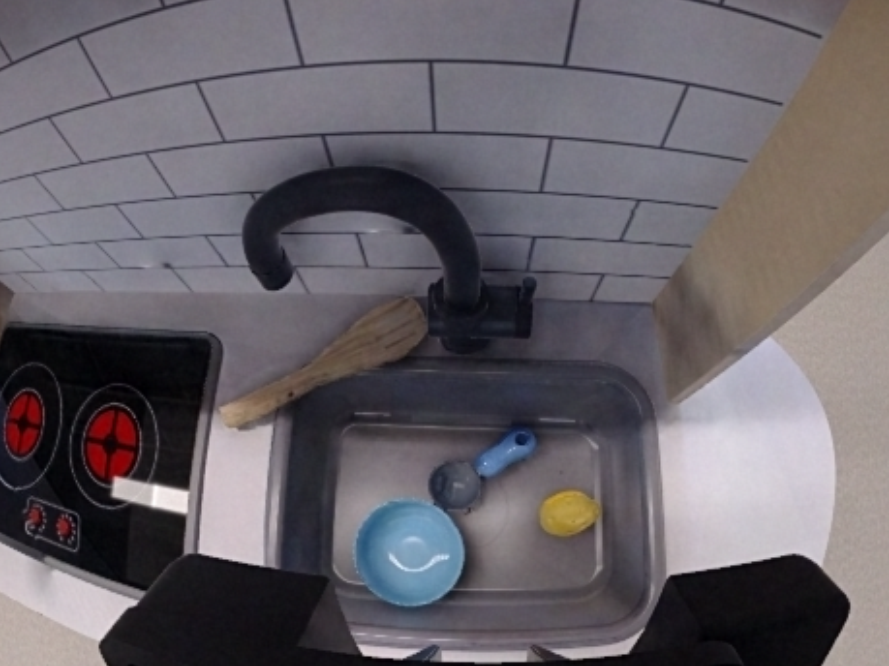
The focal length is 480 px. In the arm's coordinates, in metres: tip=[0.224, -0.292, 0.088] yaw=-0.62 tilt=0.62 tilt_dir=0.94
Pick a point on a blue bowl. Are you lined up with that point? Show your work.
Blue bowl: pixel (419, 562)
Going straight down, the gripper lands at: (477, 591)
Gap right in the picture ≈ -0.040 m
Gap up in the picture ≈ 0.020 m
Picture right, in the arm's axes = (cos(yaw), sin(yaw)) = (cos(-0.62), sin(-0.62)) = (0.814, -0.581)
Picture up, in the arm's axes = (-sin(yaw), cos(yaw)) = (0.581, 0.814)
Move = gap right * picture right + gap up * picture up = -0.040 * (0.814, -0.581) + 0.020 * (0.581, 0.814) = (-0.021, 0.040) m
New position = tip + move = (0.224, -0.292) + (-0.021, 0.040) = (0.203, -0.252) m
Distance to move = sqrt((-0.021)^2 + 0.040^2) = 0.045 m
Lined up (within 0.02 m)? 0.045 >= 0.02, so no
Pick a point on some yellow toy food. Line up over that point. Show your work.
Yellow toy food: pixel (582, 510)
Going straight down, the gripper lands at: (477, 591)
Gap right in the picture ≈ 0.067 m
Gap up in the picture ≈ 0.056 m
Picture right, in the arm's axes = (cos(yaw), sin(yaw)) = (cos(-0.62), sin(-0.62)) = (0.814, -0.581)
Picture up, in the arm's axes = (-sin(yaw), cos(yaw)) = (0.581, 0.814)
Move = gap right * picture right + gap up * picture up = 0.067 * (0.814, -0.581) + 0.056 * (0.581, 0.814) = (0.087, 0.007) m
New position = tip + move = (0.224, -0.292) + (0.087, 0.007) = (0.311, -0.285) m
Distance to move = sqrt(0.087^2 + 0.007^2) = 0.087 m
Already lined up (within 0.02 m)? 0.087 >= 0.02, so no
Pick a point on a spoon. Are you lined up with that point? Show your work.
Spoon: pixel (459, 479)
Going straight down, the gripper lands at: (477, 591)
Gap right in the picture ≈ -0.013 m
Gap up in the picture ≈ 0.080 m
Picture right, in the arm's axes = (cos(yaw), sin(yaw)) = (cos(-0.62), sin(-0.62)) = (0.814, -0.581)
Picture up, in the arm's axes = (-sin(yaw), cos(yaw)) = (0.581, 0.814)
Move = gap right * picture right + gap up * picture up = -0.013 * (0.814, -0.581) + 0.080 * (0.581, 0.814) = (0.036, 0.073) m
New position = tip + move = (0.224, -0.292) + (0.036, 0.073) = (0.260, -0.219) m
Distance to move = sqrt(0.036^2 + 0.073^2) = 0.081 m
Lined up (within 0.02 m)? 0.081 >= 0.02, so no
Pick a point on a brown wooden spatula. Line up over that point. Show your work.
Brown wooden spatula: pixel (372, 337)
Going straight down, the gripper lands at: (477, 591)
Gap right in the picture ≈ -0.069 m
Gap up in the picture ≈ 0.159 m
Picture right, in the arm's axes = (cos(yaw), sin(yaw)) = (cos(-0.62), sin(-0.62)) = (0.814, -0.581)
Picture up, in the arm's axes = (-sin(yaw), cos(yaw)) = (0.581, 0.814)
Move = gap right * picture right + gap up * picture up = -0.069 * (0.814, -0.581) + 0.159 * (0.581, 0.814) = (0.036, 0.170) m
New position = tip + move = (0.224, -0.292) + (0.036, 0.170) = (0.260, -0.122) m
Distance to move = sqrt(0.036^2 + 0.170^2) = 0.174 m
Already lined up (within 0.02 m)? 0.174 >= 0.02, so no
